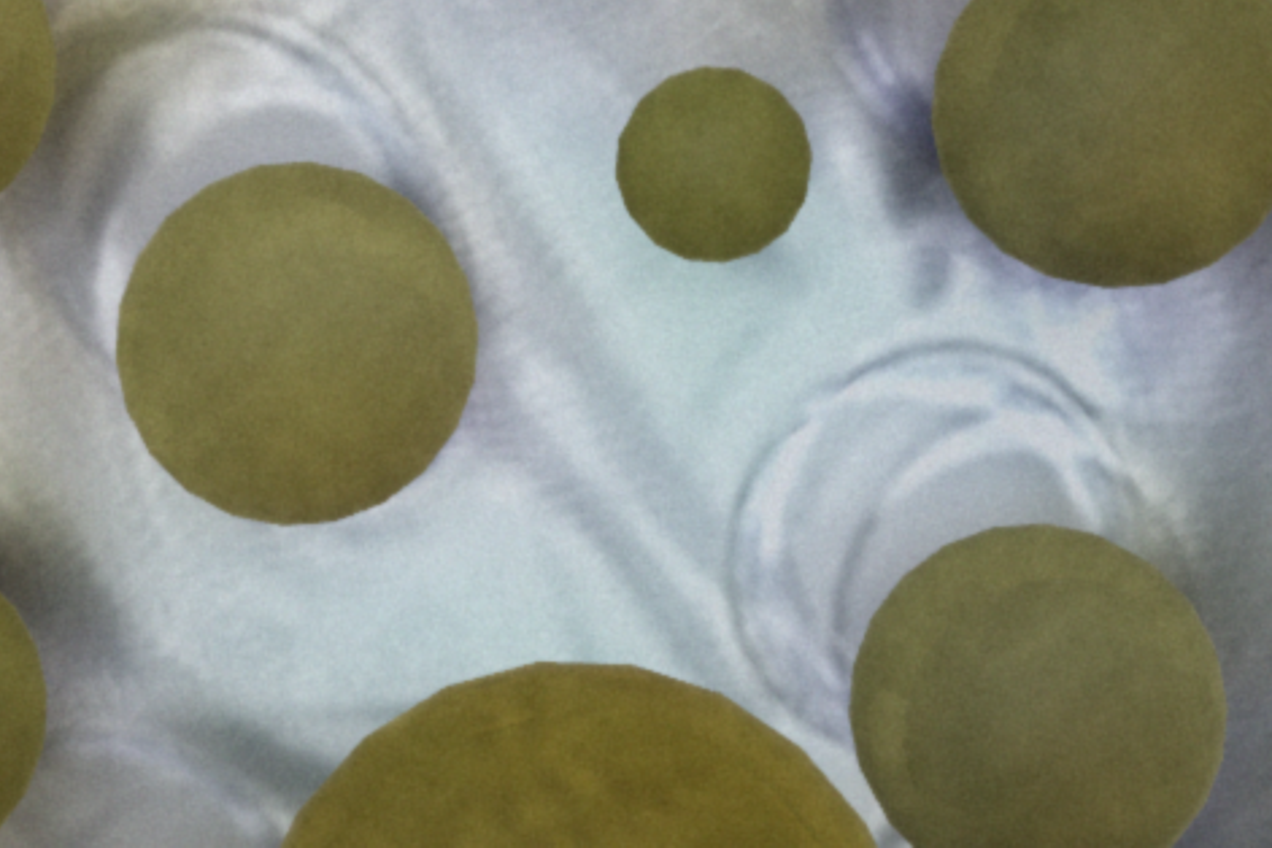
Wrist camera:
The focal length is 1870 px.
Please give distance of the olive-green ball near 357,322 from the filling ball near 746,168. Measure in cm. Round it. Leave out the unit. 4
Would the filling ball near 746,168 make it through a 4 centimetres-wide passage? yes
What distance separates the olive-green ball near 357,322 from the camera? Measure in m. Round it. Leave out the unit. 0.17
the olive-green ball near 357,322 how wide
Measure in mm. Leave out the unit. 35
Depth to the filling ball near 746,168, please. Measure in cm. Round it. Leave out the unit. 18
